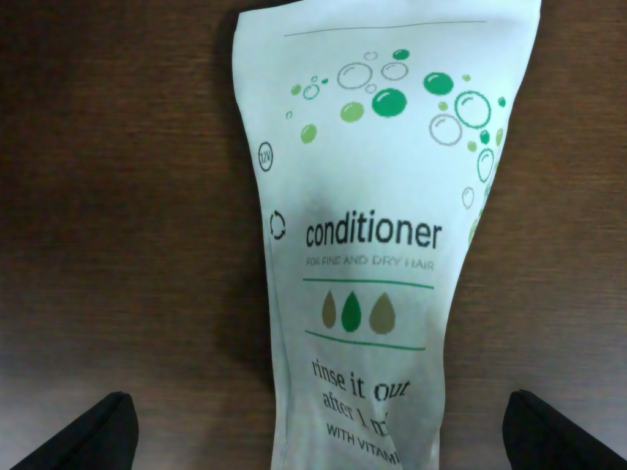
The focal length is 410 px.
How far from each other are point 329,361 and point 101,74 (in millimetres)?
106

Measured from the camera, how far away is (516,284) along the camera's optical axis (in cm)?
11.4

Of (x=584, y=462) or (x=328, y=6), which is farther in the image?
(x=328, y=6)

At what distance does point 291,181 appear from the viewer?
0.095 meters

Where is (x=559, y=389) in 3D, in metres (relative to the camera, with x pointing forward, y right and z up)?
(0.113, 0.067, -0.042)

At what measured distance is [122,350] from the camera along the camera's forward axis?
120 millimetres

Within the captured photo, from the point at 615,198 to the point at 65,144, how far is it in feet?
0.516

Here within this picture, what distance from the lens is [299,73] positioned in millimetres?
97

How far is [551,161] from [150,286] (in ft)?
0.389

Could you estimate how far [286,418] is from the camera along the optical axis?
3.81 inches

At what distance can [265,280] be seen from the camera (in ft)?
0.388

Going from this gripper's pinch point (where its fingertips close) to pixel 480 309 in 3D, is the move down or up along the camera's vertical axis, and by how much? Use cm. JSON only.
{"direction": "up", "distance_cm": 2.0}

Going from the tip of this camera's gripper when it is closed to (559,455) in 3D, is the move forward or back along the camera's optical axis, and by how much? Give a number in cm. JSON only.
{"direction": "back", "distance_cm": 2.2}

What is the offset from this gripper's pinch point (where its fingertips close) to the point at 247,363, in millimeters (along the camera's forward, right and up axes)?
(24, -20, 4)

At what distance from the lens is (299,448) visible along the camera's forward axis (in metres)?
0.092

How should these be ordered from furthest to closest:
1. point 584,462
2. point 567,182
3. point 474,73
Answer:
point 567,182 > point 474,73 > point 584,462

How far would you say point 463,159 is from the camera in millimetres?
83

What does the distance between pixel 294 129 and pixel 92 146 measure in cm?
6.7

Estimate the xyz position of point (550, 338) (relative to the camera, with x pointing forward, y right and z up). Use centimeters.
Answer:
(11.4, 6.5, -2.8)

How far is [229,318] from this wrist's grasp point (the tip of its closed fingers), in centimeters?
3.9

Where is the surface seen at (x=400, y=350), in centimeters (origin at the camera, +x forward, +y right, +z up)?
(7.3, 1.5, -2.0)

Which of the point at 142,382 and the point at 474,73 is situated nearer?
the point at 474,73

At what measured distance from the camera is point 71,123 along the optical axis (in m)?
0.122

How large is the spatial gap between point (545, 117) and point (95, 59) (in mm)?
131

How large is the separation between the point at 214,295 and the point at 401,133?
7.0cm

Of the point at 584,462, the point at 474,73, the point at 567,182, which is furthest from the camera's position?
the point at 567,182
